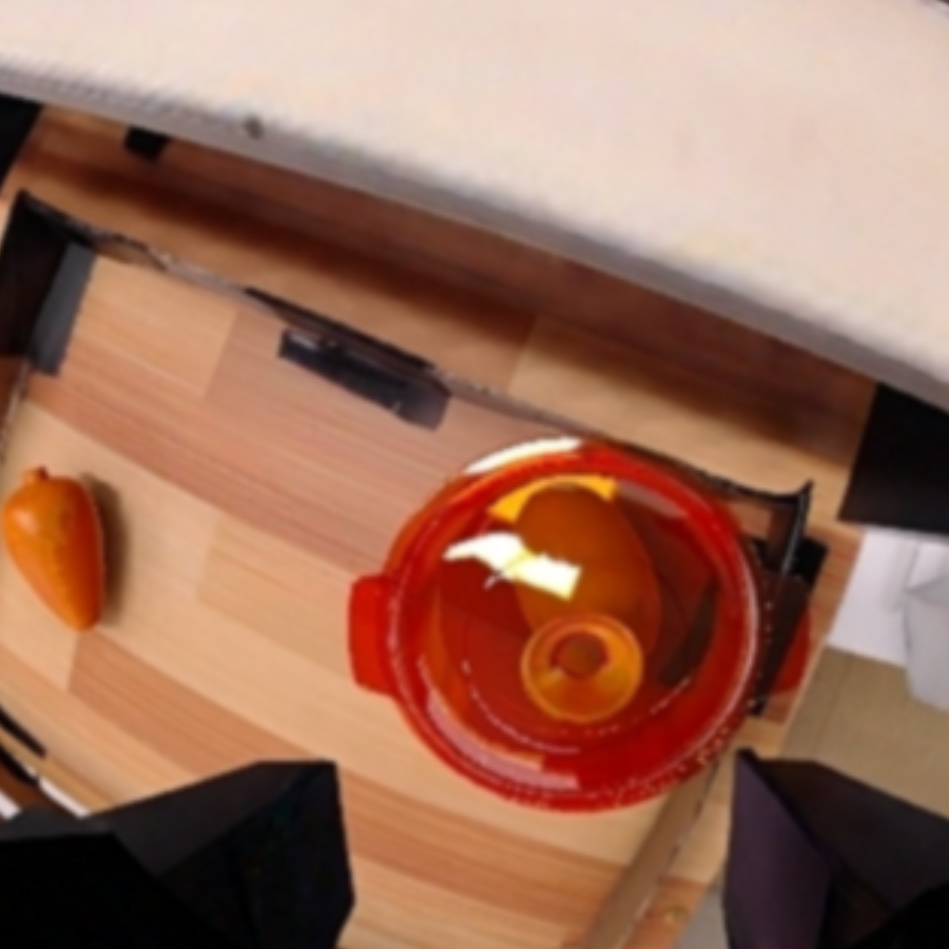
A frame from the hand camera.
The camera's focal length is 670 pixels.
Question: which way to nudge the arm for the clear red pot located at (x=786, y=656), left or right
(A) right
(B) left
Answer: A

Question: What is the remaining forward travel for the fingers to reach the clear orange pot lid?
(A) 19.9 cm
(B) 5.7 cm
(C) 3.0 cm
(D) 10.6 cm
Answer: B

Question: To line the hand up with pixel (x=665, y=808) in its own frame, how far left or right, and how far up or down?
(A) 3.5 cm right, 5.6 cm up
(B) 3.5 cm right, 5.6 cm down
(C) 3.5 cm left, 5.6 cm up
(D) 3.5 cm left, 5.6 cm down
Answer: B

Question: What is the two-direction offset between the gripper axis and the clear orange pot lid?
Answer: 1.8 cm right, 1.6 cm up

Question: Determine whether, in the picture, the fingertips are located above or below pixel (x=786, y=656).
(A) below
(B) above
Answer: A

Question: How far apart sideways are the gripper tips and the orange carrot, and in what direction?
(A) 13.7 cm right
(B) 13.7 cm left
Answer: B

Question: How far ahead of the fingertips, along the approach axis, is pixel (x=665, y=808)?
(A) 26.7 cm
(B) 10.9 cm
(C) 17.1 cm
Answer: B

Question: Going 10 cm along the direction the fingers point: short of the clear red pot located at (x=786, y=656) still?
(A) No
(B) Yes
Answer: A

